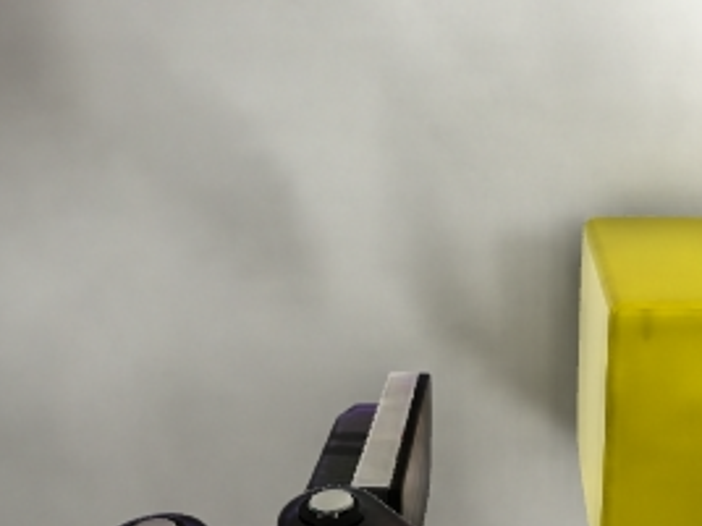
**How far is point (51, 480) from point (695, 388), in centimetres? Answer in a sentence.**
A string stretched from point (51, 480) to point (695, 388) would measure 14.4 centimetres.

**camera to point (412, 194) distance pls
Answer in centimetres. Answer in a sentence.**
Relative to the camera, point (412, 194) sits at a depth of 18.1 centimetres.

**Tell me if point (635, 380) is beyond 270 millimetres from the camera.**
Nope

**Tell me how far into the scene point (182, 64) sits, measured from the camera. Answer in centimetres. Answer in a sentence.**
Looking through the camera, point (182, 64) is about 18.2 centimetres away.

